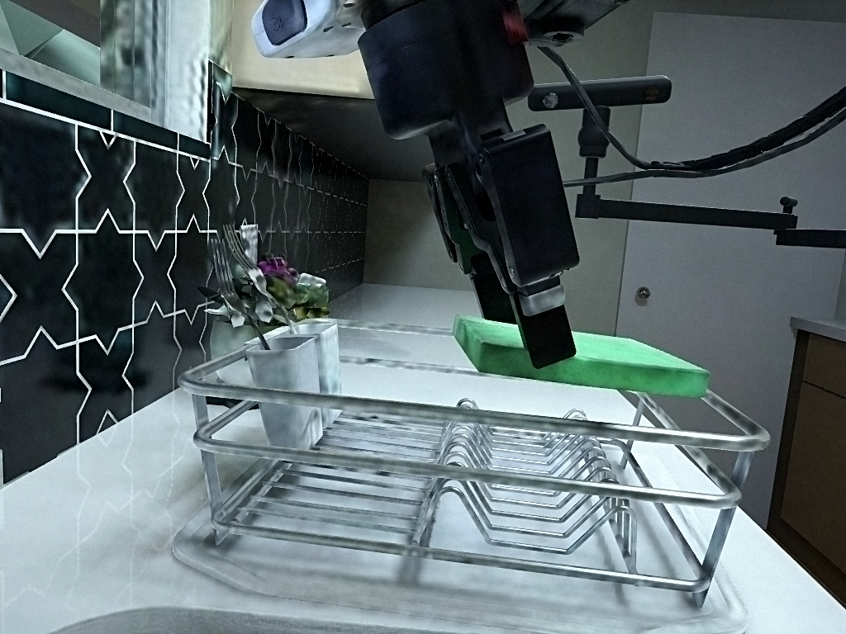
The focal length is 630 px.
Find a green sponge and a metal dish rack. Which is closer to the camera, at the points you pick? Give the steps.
Green sponge: pixel (501, 346), depth: about 28.5 cm
Metal dish rack: pixel (508, 423), depth: about 37.5 cm
Depths: 28.5 < 37.5
Answer: green sponge
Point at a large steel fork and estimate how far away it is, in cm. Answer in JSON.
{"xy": [260, 281], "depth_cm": 61.7}
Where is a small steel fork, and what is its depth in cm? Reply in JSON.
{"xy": [229, 297], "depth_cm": 53.5}
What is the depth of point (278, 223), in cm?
127.5
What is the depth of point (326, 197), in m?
1.730
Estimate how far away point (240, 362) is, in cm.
77.1
